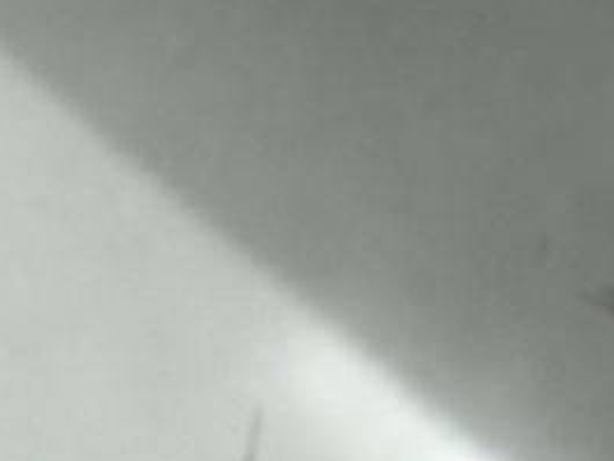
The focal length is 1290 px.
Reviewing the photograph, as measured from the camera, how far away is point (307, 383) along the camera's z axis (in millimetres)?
687

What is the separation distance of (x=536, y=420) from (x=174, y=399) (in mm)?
190

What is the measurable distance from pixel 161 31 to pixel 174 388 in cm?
23.7

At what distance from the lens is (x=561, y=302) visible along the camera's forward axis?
696 millimetres

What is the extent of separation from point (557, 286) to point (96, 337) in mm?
251

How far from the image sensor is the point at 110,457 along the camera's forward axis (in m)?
0.678

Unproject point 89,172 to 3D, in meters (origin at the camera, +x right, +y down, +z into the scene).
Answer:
(-0.123, -0.033, 0.765)

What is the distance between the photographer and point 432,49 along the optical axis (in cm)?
78.8

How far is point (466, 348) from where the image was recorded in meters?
0.688

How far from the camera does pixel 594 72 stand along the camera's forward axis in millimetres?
769

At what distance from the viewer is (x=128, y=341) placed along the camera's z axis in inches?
27.93

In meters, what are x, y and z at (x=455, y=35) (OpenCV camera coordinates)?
(0.091, -0.119, 0.792)

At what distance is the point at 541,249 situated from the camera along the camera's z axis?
2.341ft

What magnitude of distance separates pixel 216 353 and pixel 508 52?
257 millimetres

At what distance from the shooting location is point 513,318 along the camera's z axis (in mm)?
694

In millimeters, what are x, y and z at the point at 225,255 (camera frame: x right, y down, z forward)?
(-44, 14, 730)
